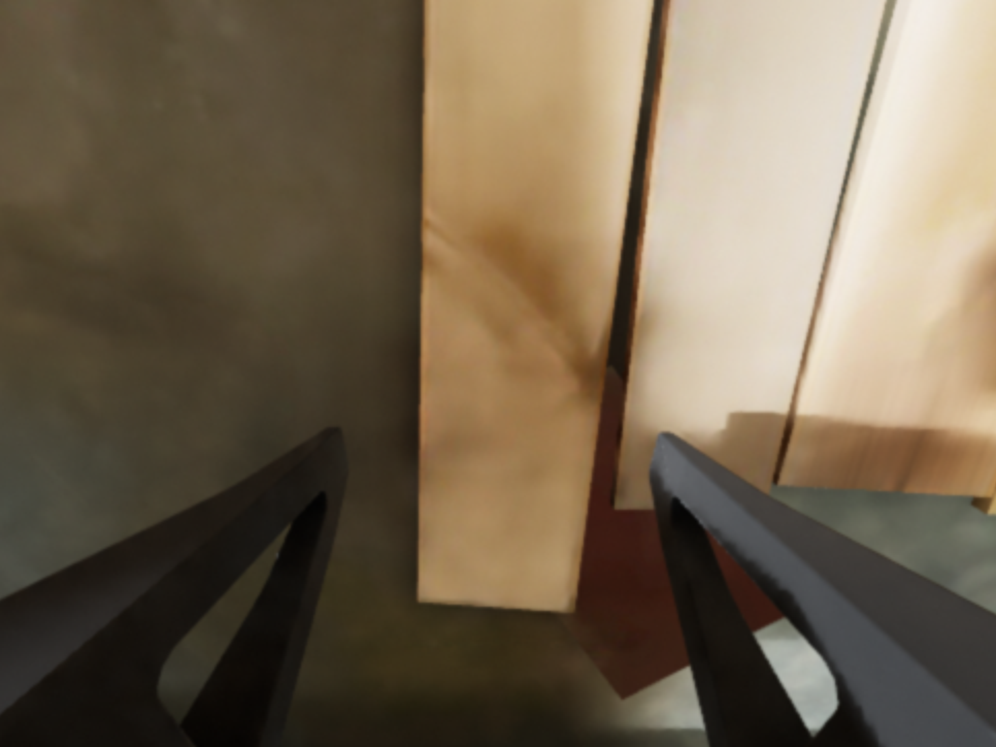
As seen by the hand camera, should the hand move up or down to line up on the wooden slat near 772,141?
(A) down (B) up
-> (B)
Teleop check: in the wrist view, should I jog up or down to line up with the surface at 456,238, and how far?
(A) up by 1.5 inches (B) down by 1.5 inches
-> (A)
Before grasping the wooden slat near 772,141, does the gripper need to go left?
(A) No (B) Yes
-> (A)
Left or right of the gripper: the surface at 456,238?
(A) right (B) left
-> (B)
How far does the TCP still need to travel forward to reach the level of the wooden slat near 772,141?
(A) 1.1 inches (B) 0.7 inches (C) 1.9 inches (D) 0.4 inches
-> (C)
